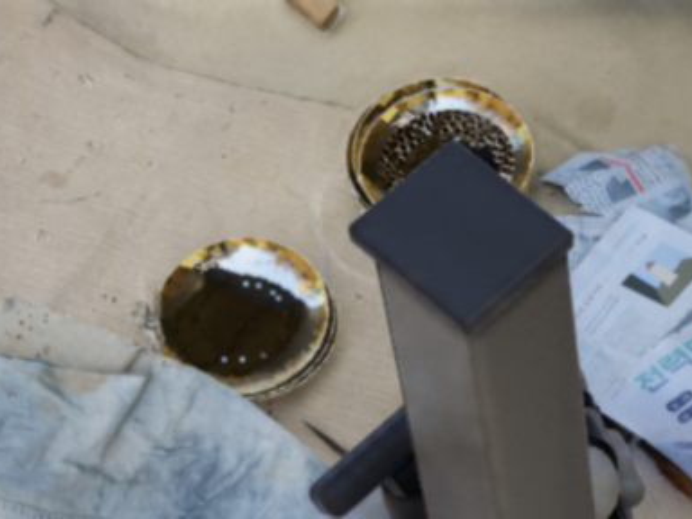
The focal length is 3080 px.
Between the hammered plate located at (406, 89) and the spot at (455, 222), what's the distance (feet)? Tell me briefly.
I get 4.9 feet.
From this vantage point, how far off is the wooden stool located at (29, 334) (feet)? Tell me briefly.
It's roughly 10.9 feet from the lens.
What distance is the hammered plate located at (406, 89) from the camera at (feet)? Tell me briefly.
Around 12.2 feet.
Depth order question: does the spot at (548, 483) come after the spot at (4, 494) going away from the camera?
no
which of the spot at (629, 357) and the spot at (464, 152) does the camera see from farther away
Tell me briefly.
The spot at (629, 357), I'd say.
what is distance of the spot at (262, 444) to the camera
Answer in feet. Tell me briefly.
Around 10.7 feet.
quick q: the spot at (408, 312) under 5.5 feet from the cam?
no
